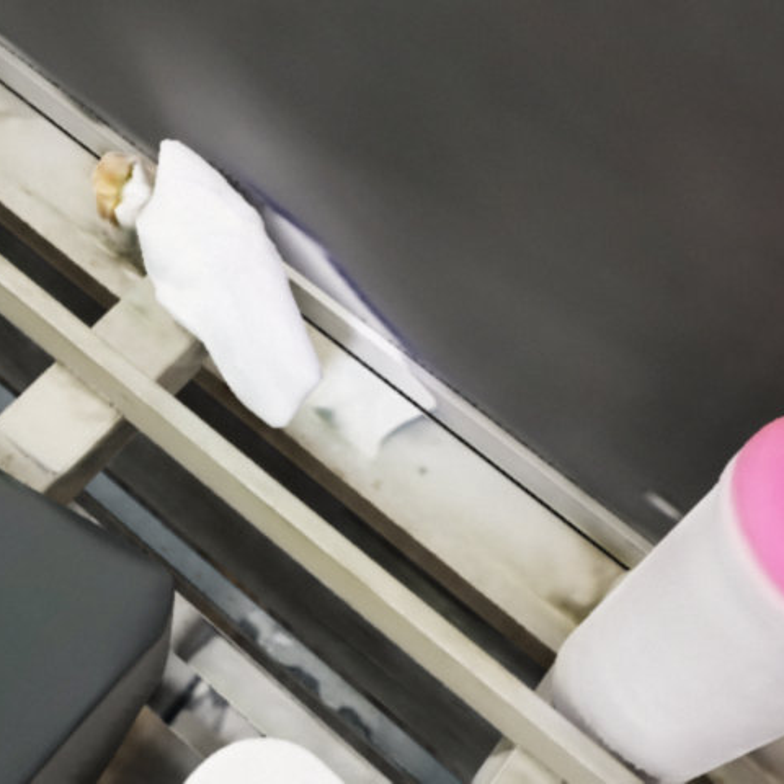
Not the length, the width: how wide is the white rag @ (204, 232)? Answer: About 5.2 centimeters
